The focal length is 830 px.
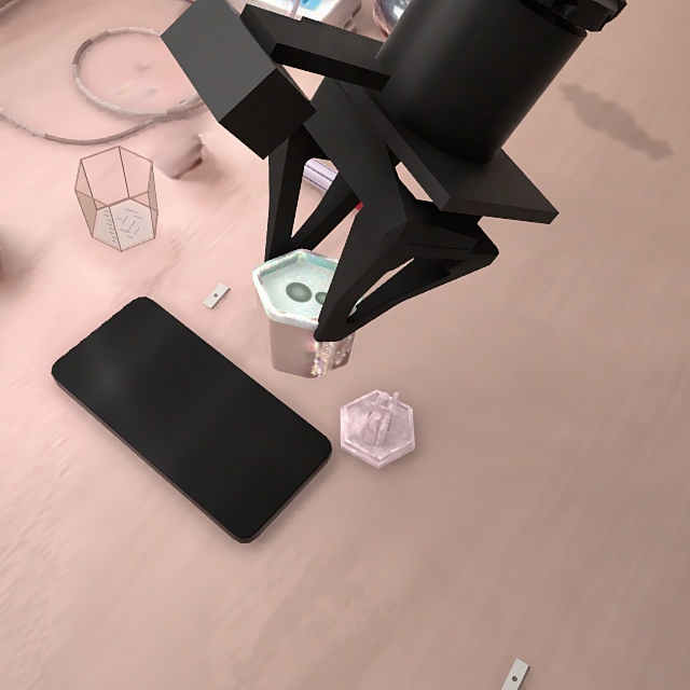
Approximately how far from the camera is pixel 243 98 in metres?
0.23

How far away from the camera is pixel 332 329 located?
13.54 inches

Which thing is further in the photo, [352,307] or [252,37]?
[352,307]

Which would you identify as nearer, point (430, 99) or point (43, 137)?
point (430, 99)

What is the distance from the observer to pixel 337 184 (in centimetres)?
36.3

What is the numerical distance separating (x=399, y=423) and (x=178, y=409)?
0.12 meters

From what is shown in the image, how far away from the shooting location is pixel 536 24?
26.1 cm

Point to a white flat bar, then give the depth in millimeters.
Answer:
(512,681), 383 millimeters

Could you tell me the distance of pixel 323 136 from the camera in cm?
30.6

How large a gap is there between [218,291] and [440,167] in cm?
24.0

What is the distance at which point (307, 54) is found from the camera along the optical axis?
0.796 ft

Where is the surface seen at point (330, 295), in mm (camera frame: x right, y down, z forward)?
(-6, -19, 327)

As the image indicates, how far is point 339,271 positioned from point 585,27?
119 millimetres

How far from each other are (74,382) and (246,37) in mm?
263

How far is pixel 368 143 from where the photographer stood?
0.29m

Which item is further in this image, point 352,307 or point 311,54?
point 352,307

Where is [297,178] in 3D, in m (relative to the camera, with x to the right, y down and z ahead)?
(-0.019, -0.067, 0.333)

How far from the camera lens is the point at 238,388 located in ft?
1.47

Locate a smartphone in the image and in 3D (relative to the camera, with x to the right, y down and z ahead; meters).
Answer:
(155, 354), at (-0.104, 0.005, 0.456)
